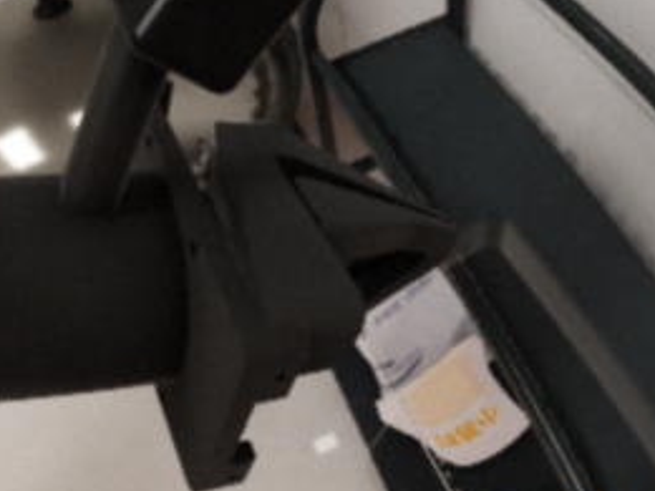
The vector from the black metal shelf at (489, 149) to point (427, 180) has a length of 4 cm.
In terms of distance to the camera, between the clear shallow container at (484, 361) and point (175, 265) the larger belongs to the clear shallow container at (484, 361).
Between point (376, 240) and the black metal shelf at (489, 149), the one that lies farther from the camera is the black metal shelf at (489, 149).
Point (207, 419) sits 13 cm from the camera.
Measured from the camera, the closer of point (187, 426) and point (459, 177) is point (187, 426).
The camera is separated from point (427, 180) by 32 cm.
